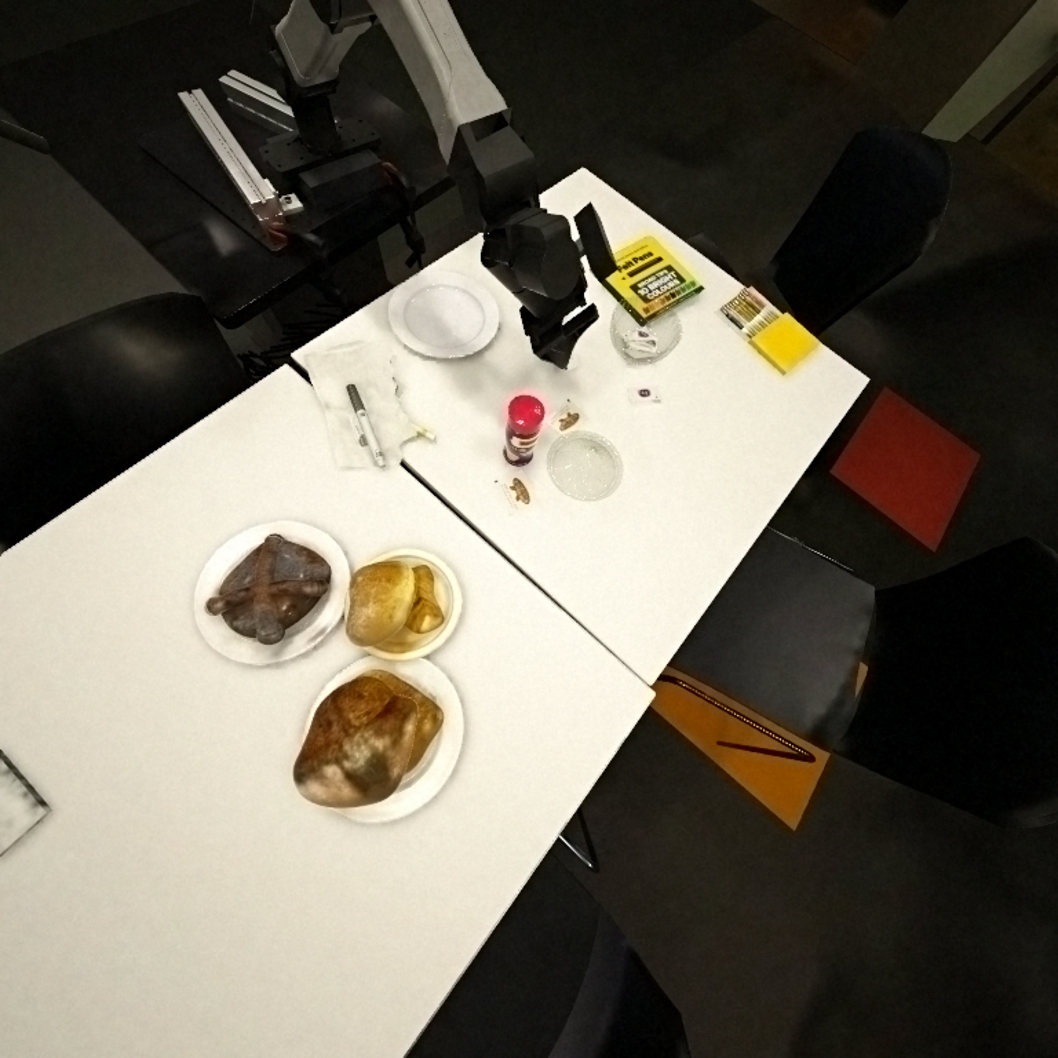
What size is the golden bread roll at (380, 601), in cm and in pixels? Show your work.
Physical size ≈ 9.6 cm
Opposite edges: (380, 562), (380, 641)
Size in the image = 641 - 562 = 79 px
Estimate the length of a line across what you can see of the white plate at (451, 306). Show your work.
Physical size ≈ 19.0 cm
Opposite edges: (388, 314), (500, 314)
Size in the image = 500 - 388 = 112 px
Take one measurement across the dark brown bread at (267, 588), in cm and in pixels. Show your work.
Physical size ≈ 10.9 cm
Opposite edges: (241, 562), (300, 621)
Size in the image = √((300 - 241)² + (621 - 562)²) = 83 px
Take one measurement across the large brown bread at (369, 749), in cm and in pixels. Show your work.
Physical size ≈ 11.0 cm
Opposite edges: (310, 726), (407, 765)
Size in the image = √((407 - 310)² + (765 - 726)²) = 105 px
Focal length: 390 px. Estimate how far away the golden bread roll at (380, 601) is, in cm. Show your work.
Depth = focal length × physical size / size in the image = 390 × 9.6 / 79 = 47.4 cm
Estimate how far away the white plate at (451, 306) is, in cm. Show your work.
Depth = focal length × physical size / size in the image = 390 × 19.0 / 112 = 66.2 cm
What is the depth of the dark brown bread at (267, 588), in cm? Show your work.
Depth = focal length × physical size / size in the image = 390 × 10.9 / 83 = 51.2 cm
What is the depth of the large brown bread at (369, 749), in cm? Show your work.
Depth = focal length × physical size / size in the image = 390 × 11.0 / 105 = 40.9 cm
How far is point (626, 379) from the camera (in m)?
0.70
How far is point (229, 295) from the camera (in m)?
0.64
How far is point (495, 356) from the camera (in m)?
0.68
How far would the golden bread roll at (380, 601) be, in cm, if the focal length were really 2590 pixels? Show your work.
Depth = focal length × physical size / size in the image = 2590 × 9.6 / 79 = 314.7 cm
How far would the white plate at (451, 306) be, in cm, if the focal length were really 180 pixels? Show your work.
Depth = focal length × physical size / size in the image = 180 × 19.0 / 112 = 30.5 cm
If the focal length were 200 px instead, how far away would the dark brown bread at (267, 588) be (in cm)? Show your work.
Depth = focal length × physical size / size in the image = 200 × 10.9 / 83 = 26.3 cm
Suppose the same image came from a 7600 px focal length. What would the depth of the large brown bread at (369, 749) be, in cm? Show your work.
Depth = focal length × physical size / size in the image = 7600 × 11.0 / 105 = 796.2 cm
